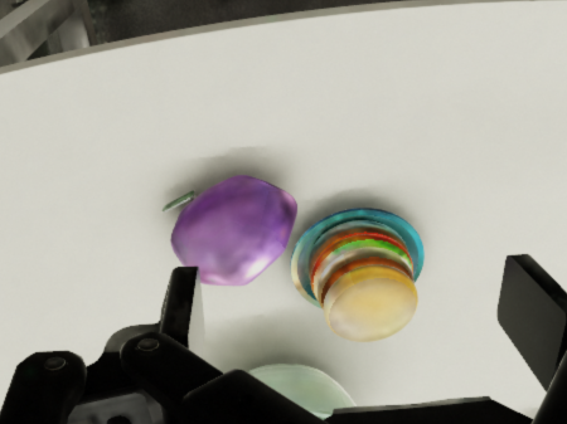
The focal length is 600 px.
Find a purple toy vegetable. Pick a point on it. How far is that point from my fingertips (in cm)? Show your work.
Where the fingertips would meet: at (351, 272), depth ≈ 17.2 cm
Purple toy vegetable: at (251, 214), depth ≈ 36.3 cm
Ahead = object depth − fingertip depth = 36.3 − 17.2 = 19.1 cm
Right of the fingertips ≈ -2.1 cm
Down from the fingertips ≈ -2.5 cm
Distance = √(ahead² + right² + down²) = √(19.1² + (-2.1)² + (-2.5)²) = 19.4 cm
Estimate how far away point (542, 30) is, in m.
0.340
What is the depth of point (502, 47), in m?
0.348
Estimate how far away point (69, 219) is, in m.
0.421
